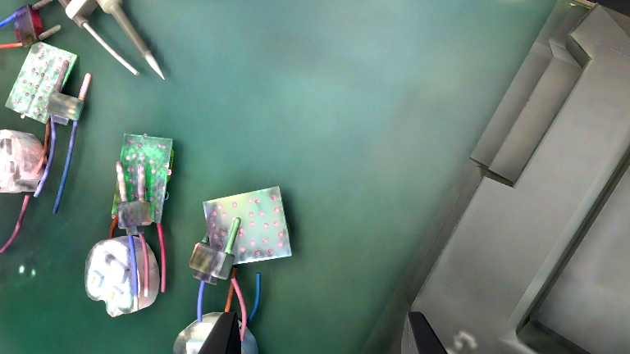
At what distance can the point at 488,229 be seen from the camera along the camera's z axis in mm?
206

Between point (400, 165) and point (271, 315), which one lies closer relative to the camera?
point (400, 165)

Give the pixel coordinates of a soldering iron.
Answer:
[79,15]

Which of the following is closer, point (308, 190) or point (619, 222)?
point (619, 222)

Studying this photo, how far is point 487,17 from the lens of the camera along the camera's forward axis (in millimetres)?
253

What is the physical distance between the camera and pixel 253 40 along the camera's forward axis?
0.301 metres

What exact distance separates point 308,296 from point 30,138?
203mm

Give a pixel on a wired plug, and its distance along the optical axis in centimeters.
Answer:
[29,23], 35.5 centimeters

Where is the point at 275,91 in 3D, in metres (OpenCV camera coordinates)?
(-0.020, -0.044, 0.296)

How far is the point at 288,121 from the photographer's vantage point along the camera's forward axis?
0.293 metres

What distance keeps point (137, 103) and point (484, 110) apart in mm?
193

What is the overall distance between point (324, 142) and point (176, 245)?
0.105 meters

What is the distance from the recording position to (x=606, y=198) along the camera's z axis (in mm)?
210

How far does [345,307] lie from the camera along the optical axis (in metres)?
0.282

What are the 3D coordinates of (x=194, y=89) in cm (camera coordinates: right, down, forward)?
(-6.5, -4.8, 31.6)

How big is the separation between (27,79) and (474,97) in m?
0.266

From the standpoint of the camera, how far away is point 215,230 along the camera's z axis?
0.973ft

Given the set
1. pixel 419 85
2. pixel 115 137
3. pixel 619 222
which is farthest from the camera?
pixel 115 137

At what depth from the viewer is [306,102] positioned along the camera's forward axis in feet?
0.949
